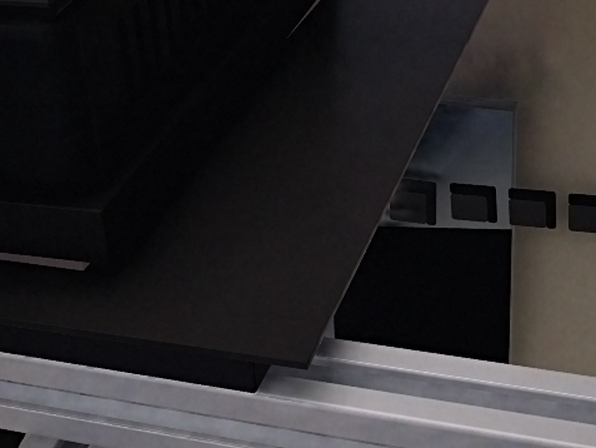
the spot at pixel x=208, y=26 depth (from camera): 29.0 cm.
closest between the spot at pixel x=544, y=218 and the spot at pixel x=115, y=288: The spot at pixel x=115, y=288.
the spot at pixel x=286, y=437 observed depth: 24.6 cm.
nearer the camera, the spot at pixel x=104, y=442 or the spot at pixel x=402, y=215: The spot at pixel x=104, y=442.
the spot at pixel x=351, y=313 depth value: 66.3 cm.
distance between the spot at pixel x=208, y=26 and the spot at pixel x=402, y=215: 34.2 cm.
